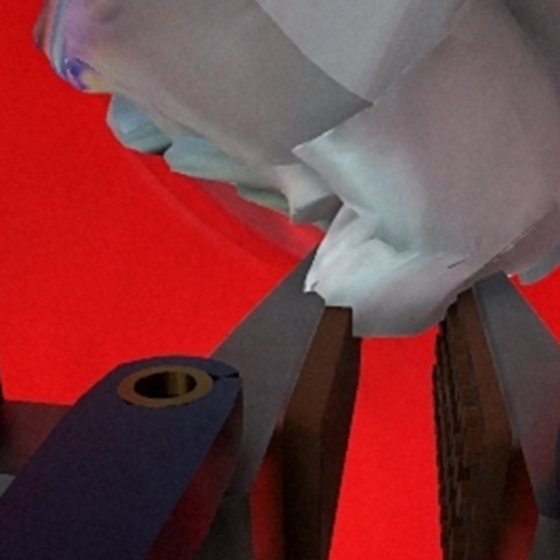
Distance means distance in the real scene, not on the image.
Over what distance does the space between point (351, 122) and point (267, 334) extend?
2.9 centimetres

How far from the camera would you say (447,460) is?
64mm

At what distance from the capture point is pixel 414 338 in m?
0.26

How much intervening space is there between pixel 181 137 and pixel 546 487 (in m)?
0.08

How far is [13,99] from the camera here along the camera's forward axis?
0.633ft

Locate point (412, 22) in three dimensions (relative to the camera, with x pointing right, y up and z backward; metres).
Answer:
(0.015, 0.031, -0.077)

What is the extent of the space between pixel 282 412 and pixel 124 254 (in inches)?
7.35

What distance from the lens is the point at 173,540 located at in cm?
2.9

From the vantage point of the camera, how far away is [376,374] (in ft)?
0.82

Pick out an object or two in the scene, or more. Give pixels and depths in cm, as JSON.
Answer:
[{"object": "grey cloth", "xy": [384, 89], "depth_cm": 7.8}]

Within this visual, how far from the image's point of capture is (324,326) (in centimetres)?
6.8

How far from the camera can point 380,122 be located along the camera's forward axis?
0.08m

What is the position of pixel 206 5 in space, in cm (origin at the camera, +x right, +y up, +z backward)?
(-0.8, 2.9, -6.9)

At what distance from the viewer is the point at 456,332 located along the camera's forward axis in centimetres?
7.2
